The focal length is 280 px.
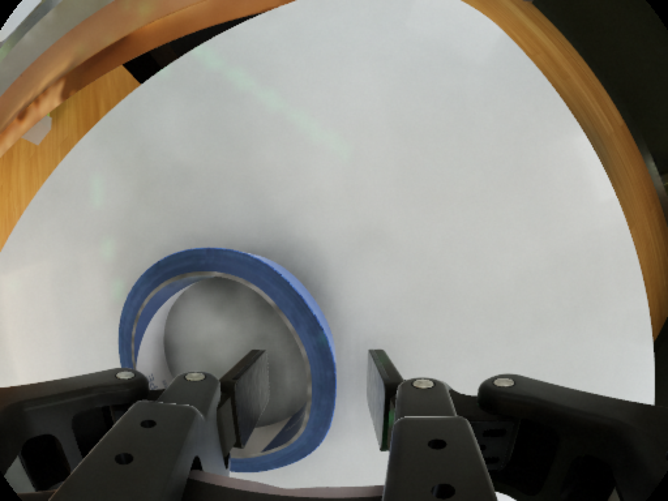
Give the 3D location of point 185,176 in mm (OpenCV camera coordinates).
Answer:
(-74, -37, 120)

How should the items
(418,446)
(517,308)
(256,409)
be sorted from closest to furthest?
(418,446) → (256,409) → (517,308)

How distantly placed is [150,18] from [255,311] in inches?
8.27

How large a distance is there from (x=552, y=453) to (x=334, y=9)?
8.86 inches

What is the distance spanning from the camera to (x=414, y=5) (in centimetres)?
13.1

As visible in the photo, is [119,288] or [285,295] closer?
[285,295]

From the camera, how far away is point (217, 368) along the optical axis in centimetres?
11.3

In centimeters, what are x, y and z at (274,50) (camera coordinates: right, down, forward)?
(-3.4, -11.5, 12.6)

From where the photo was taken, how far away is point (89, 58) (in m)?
0.112

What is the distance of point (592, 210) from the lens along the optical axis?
12.0 cm

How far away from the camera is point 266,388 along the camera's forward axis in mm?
94

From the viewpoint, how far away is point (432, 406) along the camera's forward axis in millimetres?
44

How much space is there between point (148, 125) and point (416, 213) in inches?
6.10

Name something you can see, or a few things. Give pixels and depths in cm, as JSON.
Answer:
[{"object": "blue masking tape", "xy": [295, 445], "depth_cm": 8.6}]

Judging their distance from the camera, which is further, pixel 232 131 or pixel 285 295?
pixel 232 131

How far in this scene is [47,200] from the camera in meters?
0.120

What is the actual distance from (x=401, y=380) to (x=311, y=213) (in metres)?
0.078

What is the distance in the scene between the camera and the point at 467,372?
113 mm
